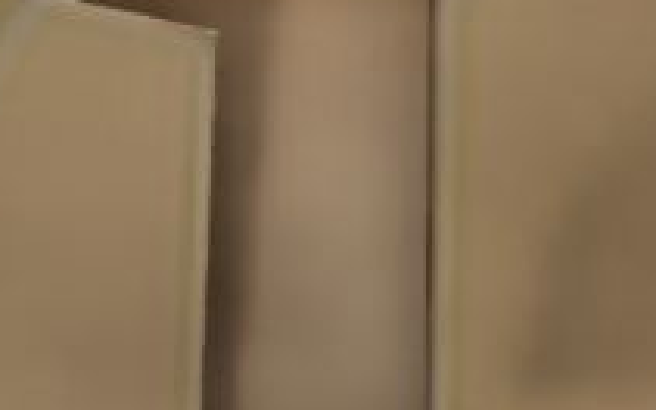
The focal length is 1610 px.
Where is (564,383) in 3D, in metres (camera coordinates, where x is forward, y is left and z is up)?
(0.127, -0.019, -0.014)

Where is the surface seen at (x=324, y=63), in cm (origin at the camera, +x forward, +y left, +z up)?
(12.9, 0.0, 1.1)

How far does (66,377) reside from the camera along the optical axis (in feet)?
0.433

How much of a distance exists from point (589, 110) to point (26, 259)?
46 millimetres

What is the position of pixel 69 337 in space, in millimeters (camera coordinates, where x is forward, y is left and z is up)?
(131, 21, -11)

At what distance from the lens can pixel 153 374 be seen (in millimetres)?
131

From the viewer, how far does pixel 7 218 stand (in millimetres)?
130

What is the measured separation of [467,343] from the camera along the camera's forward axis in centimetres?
12.7

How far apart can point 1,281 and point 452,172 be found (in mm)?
37

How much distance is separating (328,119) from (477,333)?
2.1 centimetres

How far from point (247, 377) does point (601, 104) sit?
37 mm

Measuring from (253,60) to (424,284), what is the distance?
23 millimetres

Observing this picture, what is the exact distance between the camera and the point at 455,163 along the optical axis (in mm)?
124

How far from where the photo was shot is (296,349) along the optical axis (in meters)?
0.133

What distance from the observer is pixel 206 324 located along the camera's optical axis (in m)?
0.134

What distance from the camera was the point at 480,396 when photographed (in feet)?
0.420

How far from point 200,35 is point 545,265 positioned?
32mm

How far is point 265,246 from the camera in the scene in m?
0.132
